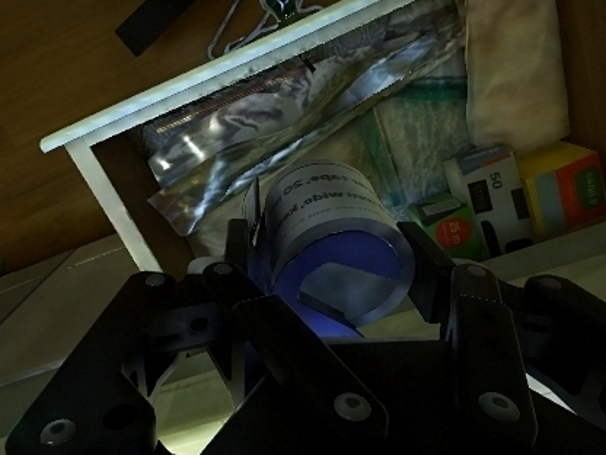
[request] Depth of pixel (235, 32) from the viewer (meters)? Digits only.
[reply] 1.004
[request] How much distance separates the camera from the crumpled shiny foil at (203, 184) (meters)? Digits only.
[reply] 0.388
[request] Tell me by how much pixel (361, 210) is farther from the camera than pixel (257, 400). I need it in meters. Digits only.
[reply] 0.061
[request] Looking at this photo, is pixel (353, 352) farther from the camera than pixel (162, 76)?
[reply] no
[request] In this picture, how far from the camera is pixel (382, 111) (meters)? Digits only.
[reply] 0.413
